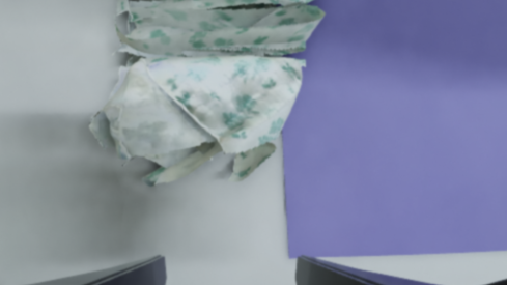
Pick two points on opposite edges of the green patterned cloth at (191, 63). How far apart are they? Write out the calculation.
Physical size: about 13.3 cm
Endpoints: (119, 47), (299, 88)
Size in the image = sqrt((299 - 119)^2 + (88 - 47)^2) = 185 px
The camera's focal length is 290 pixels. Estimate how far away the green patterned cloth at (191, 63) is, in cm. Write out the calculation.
Depth = focal length * physical size / size in the image = 290 * 13.3 / 185 = 20.8 cm
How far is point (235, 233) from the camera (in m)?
0.267
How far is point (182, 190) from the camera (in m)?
0.263
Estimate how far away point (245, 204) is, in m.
0.264
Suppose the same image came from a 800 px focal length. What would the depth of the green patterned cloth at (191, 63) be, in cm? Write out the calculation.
Depth = focal length * physical size / size in the image = 800 * 13.3 / 185 = 57.5 cm
